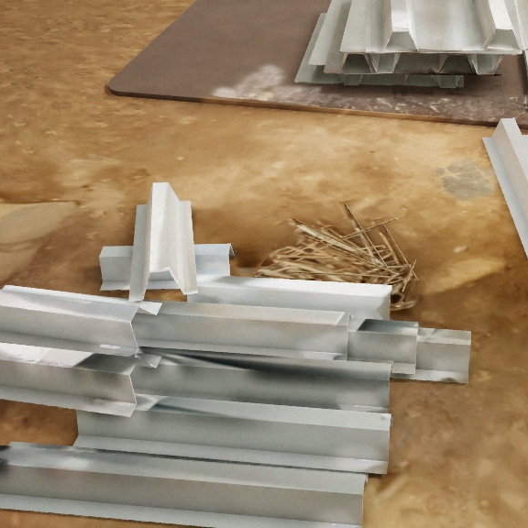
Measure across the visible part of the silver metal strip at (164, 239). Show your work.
Actual span ~ 7.7 cm
Edge pixels: (134, 242), (193, 237)
Span in the image = sqrt((193 - 134)**2 + (242 - 237)**2) = 59 px
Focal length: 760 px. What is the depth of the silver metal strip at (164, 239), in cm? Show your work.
Distance from the camera = focal length * actual span / span in the image = 760 * 7.7 / 59 = 99.2 cm
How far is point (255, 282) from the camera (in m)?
0.927
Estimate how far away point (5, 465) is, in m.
0.741
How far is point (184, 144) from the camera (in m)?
1.254
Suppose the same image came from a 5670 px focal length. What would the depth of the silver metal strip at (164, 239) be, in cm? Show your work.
Distance from the camera = focal length * actual span / span in the image = 5670 * 7.7 / 59 = 740.0 cm
